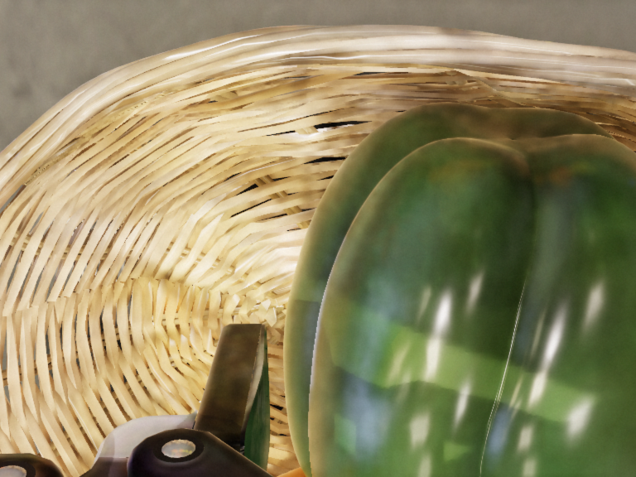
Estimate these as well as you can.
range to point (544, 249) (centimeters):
16.6
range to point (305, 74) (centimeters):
18.5
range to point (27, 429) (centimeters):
22.5
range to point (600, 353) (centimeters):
16.3
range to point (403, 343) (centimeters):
16.6
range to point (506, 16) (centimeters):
23.0
